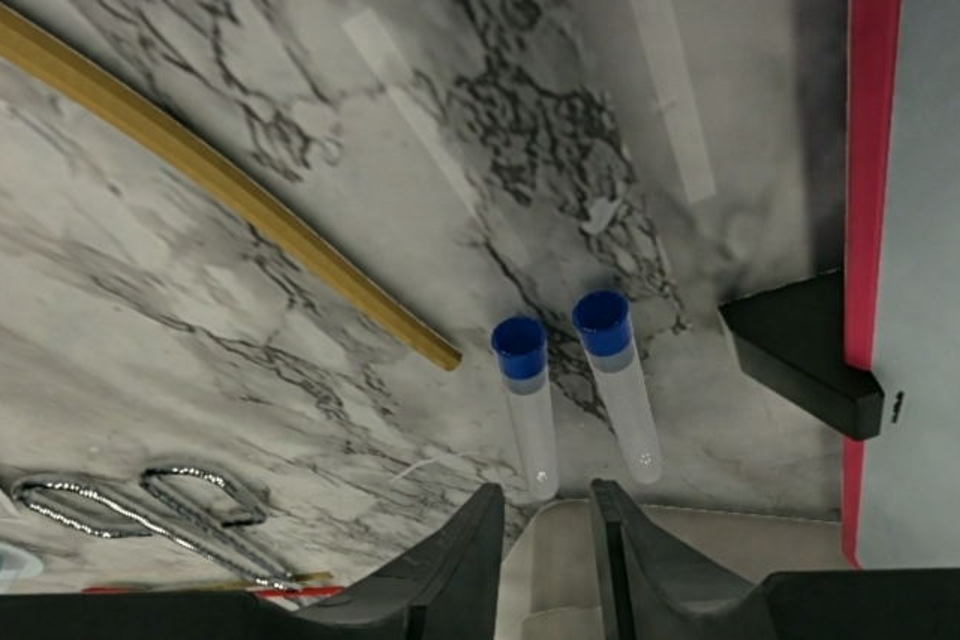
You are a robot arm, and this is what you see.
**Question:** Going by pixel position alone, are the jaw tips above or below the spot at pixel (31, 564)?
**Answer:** The jaw tips appear above the spot at pixel (31, 564) in the shot.

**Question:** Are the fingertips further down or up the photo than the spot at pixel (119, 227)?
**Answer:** In the photo, the fingertips appear further down.

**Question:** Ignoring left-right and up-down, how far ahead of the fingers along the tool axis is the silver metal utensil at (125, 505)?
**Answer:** 1.1in or so.

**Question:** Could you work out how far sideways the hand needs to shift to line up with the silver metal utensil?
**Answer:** 6.2in to the left, roughly.

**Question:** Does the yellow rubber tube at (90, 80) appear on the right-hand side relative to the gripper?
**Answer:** No.

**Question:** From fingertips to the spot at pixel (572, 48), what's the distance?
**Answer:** Around 3.8in to the spot at pixel (572, 48).

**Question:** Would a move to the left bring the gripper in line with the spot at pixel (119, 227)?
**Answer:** Yes.

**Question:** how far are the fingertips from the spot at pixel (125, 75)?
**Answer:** Close to 4.4in.

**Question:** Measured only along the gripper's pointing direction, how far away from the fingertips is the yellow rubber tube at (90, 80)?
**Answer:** 0.3in from the fingertips.

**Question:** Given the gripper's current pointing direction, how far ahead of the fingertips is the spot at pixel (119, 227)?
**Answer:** About 0.6in.

